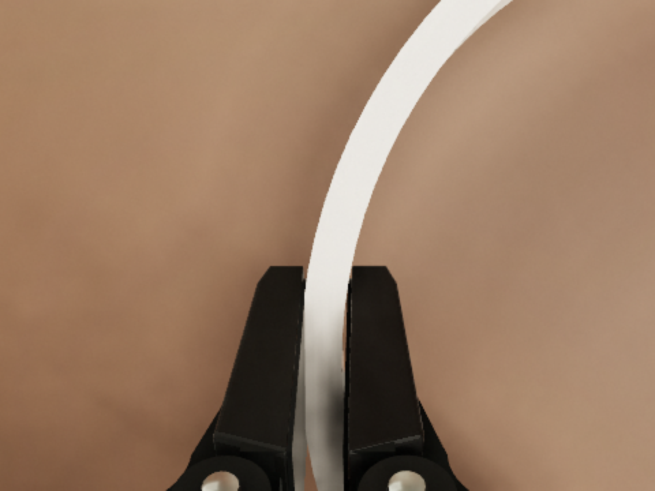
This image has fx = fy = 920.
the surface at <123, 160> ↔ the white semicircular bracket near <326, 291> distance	7.3 cm
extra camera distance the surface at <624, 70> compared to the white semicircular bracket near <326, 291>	4.5 cm
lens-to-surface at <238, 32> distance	19.1 cm
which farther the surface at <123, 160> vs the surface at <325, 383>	The surface at <123, 160>
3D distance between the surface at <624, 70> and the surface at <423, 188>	4.7 cm
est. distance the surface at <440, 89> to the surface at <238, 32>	4.3 cm
